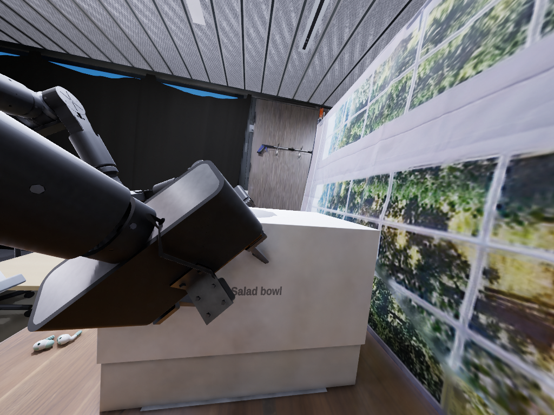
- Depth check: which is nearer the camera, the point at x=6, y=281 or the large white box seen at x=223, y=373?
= large white box seen at x=223, y=373
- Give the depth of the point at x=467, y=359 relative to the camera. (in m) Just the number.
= 0.252
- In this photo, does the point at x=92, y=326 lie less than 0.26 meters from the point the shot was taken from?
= yes
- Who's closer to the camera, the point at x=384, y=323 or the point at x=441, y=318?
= point at x=441, y=318
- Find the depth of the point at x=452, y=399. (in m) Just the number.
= 0.263
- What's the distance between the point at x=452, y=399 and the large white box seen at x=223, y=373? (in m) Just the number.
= 0.343
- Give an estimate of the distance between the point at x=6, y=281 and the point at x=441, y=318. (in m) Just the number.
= 1.039
